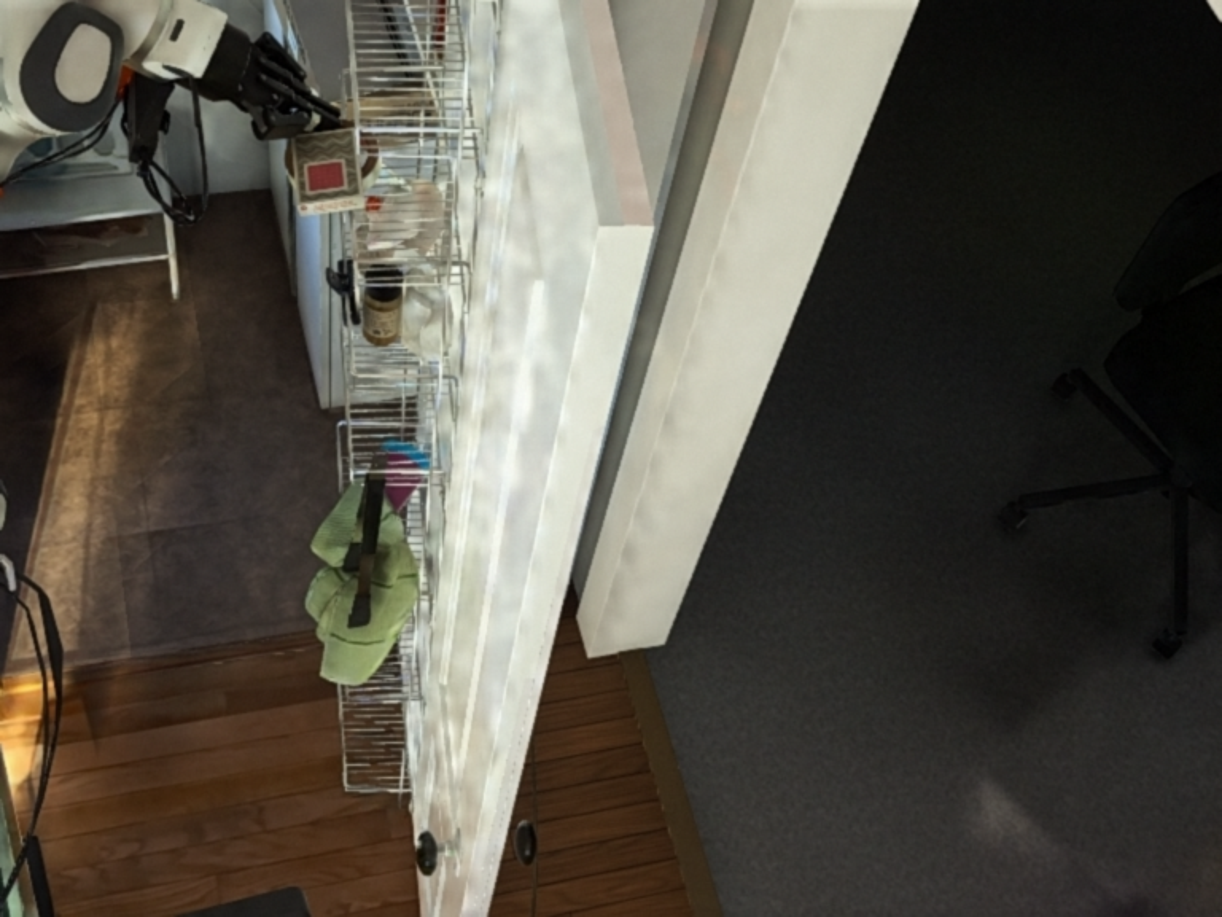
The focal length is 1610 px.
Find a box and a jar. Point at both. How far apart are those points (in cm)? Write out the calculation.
Box: pixel (333, 164), depth ~ 159.8 cm
Jar: pixel (379, 325), depth ~ 184.8 cm
Gap in the image plane ~ 13.9 cm
Depth gap = 184.8 - 159.8 = 25.0 cm
Total distance = sqrt(gap in the image plane**2 + depth gap**2) = sqrt(13.9**2 + 25.0**2) = 28.6 cm
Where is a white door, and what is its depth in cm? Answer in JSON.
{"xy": [482, 424], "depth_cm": 164.5}
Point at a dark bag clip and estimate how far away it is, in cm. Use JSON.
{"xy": [333, 282], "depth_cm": 181.8}
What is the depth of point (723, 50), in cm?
207.1
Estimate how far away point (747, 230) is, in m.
2.128
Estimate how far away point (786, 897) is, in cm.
291.8
